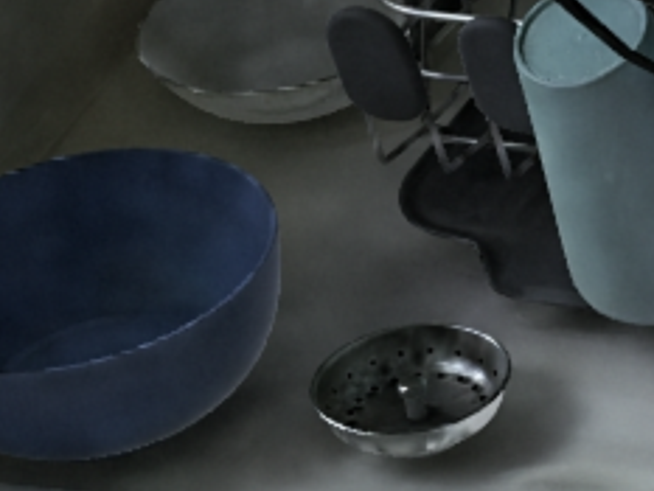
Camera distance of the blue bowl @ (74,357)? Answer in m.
2.26 m
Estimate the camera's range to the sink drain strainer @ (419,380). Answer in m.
2.16 m
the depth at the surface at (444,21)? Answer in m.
2.21 m
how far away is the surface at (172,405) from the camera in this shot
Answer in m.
2.16 m
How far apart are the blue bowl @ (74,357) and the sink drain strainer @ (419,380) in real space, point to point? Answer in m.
0.18 m
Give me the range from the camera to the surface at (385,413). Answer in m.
2.17 m
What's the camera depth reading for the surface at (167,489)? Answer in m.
2.17 m
